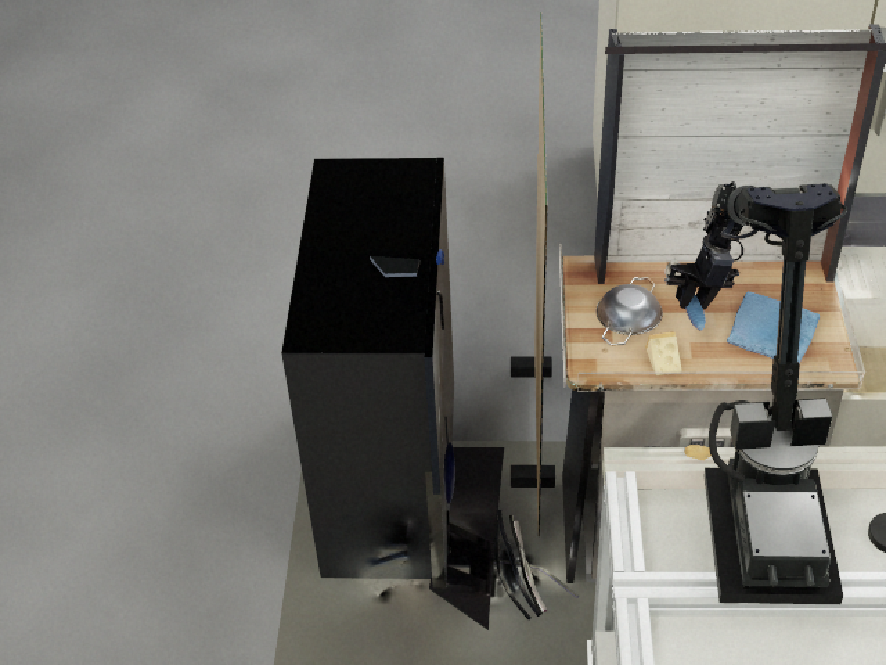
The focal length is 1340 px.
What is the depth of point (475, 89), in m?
3.18
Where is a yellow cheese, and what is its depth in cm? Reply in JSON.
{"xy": [666, 356], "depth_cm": 180.8}
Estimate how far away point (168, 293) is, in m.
2.71
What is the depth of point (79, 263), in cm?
278.7
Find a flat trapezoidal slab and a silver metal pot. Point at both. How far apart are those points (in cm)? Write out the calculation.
Flat trapezoidal slab: pixel (384, 263), depth ≈ 194.3 cm
Silver metal pot: pixel (620, 304), depth ≈ 186.3 cm
Gap across the image ≈ 33.8 cm
Depth gap = 194.3 − 186.3 = 8.0 cm
Total distance = √(gap across the image² + depth gap²) = √(33.8² + 8.0²) = 34.7 cm
